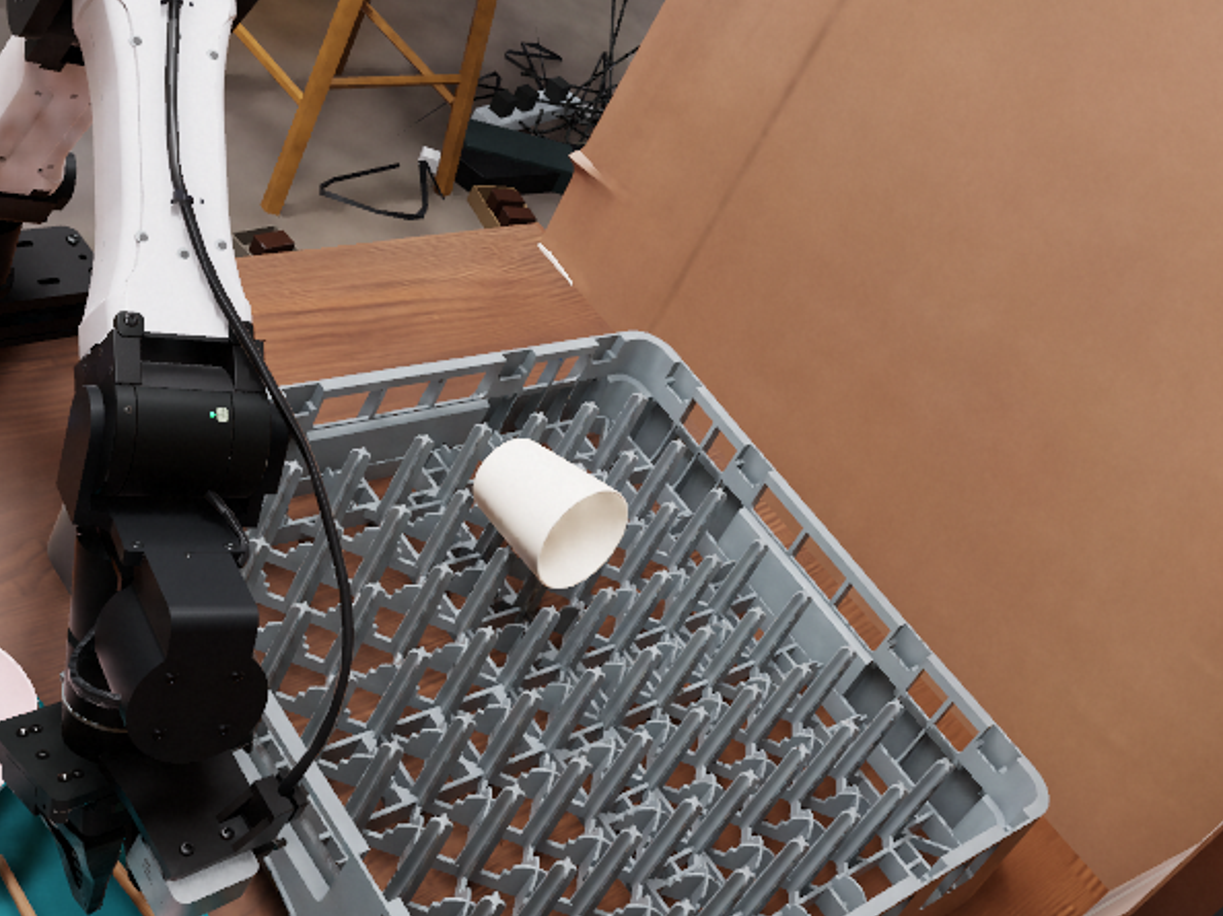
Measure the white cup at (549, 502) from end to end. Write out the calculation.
Real span ≈ 10.5 cm
Opposite edges: (500, 444), (603, 564)
Span in pixels = sqrt((603 - 500)^2 + (564 - 444)^2) = 158 px
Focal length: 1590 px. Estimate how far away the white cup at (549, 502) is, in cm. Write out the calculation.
Distance = focal length * real span / span in pixels = 1590 * 10.5 / 158 = 105.7 cm
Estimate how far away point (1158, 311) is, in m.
1.123
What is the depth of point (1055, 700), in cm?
122.3
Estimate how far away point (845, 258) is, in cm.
128.8
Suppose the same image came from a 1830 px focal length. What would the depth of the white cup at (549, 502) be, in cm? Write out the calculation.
Distance = focal length * real span / span in pixels = 1830 * 10.5 / 158 = 121.6 cm
